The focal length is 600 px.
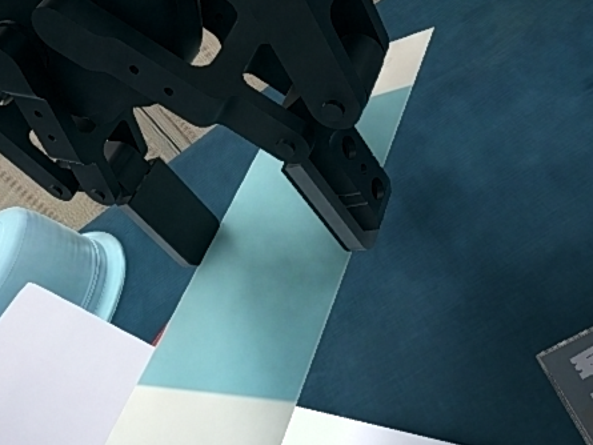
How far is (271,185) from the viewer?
0.743ft

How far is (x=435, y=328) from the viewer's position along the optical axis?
30.5 cm

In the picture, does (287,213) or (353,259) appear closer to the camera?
(287,213)

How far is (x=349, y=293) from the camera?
353 mm

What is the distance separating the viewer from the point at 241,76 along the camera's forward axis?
0.141 metres

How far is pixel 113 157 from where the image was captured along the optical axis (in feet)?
0.647

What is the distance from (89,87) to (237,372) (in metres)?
0.087

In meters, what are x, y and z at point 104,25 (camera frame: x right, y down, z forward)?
(-0.042, -0.043, 0.130)

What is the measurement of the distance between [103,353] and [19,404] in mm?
51

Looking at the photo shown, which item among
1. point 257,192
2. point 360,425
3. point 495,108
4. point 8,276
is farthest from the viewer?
point 8,276

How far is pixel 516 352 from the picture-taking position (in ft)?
0.894

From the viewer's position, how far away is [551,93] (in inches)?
14.61

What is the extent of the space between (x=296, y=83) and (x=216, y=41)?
0.782 m

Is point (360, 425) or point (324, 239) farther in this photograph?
point (360, 425)

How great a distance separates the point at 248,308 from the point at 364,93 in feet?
0.268

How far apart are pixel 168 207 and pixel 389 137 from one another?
79 mm

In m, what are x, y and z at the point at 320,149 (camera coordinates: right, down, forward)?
(0.006, -0.018, 0.151)

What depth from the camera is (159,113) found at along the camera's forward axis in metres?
0.982

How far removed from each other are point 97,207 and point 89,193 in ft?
2.589

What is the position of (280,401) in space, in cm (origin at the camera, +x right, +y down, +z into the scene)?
(-0.4, 4.6, 15.2)

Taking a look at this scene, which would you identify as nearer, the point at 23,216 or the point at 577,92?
the point at 577,92

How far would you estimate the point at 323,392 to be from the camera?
316 millimetres

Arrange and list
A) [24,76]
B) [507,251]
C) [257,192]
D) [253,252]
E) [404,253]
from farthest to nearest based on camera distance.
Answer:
[404,253] > [507,251] > [257,192] > [253,252] > [24,76]
